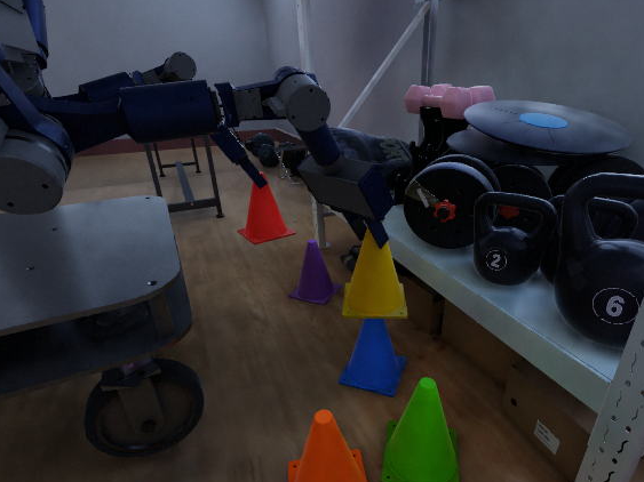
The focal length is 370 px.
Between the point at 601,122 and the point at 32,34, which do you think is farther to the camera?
the point at 601,122

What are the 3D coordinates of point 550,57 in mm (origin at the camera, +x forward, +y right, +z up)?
(1009, 640, 508)

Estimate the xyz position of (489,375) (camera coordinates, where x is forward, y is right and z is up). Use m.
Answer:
(0.794, 0.380, -0.305)

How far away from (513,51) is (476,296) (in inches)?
34.85

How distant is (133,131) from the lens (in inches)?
16.69

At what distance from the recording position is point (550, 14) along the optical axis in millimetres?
992

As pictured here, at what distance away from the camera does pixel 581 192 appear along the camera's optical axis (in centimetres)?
49.8

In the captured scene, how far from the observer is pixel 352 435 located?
683mm

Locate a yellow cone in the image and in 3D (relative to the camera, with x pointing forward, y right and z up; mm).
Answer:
(368, 284), at (705, 93, -87)

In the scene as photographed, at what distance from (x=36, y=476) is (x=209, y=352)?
1.219 feet

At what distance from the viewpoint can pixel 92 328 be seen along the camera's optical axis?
1.822ft

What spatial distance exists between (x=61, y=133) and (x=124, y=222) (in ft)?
1.25

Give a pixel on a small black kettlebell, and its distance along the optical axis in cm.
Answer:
[516,248], 63.3 cm

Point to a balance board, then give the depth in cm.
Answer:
(578, 137), 73.1 cm

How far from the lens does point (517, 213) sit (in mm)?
785

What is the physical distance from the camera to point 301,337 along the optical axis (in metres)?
0.97

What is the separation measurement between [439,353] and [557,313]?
351 mm

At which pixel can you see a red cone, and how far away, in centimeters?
[264,225], 104.3 centimeters

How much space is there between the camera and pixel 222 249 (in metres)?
1.53

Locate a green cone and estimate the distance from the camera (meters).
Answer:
[424, 428], 0.561 meters

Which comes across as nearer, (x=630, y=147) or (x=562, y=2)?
(x=630, y=147)

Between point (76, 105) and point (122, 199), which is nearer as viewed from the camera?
point (76, 105)
